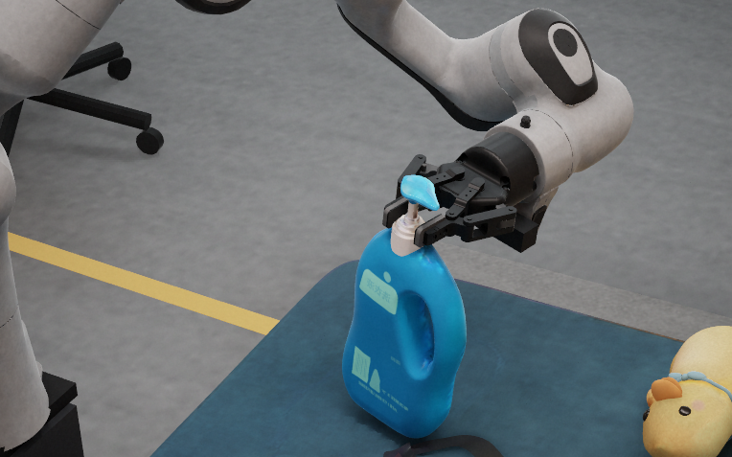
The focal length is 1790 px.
Say the depth of the blue pump bottle at column 400, row 345. I need it in m. 1.81 m.
Say the depth of point column 510, row 59. I need it in m. 1.88 m.
Say the depth of point column 482, row 63. I need it in m. 1.92 m.
Say the depth of point column 15, row 84. I need it in m. 1.71 m.
Say the depth of point column 560, row 117. I need it in m. 1.87 m.
